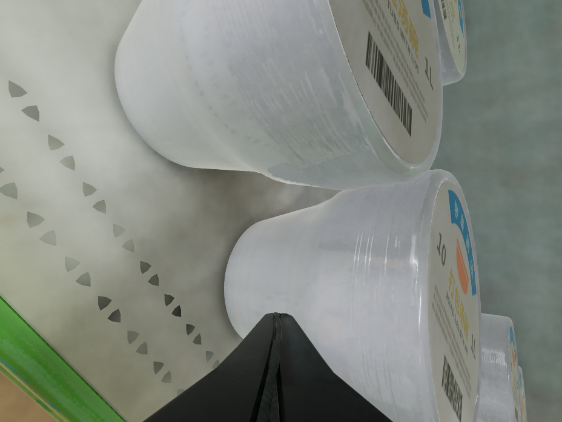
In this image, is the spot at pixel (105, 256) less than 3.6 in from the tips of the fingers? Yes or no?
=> no
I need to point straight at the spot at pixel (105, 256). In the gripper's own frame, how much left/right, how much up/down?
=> left 3.4 in and down 0.5 in
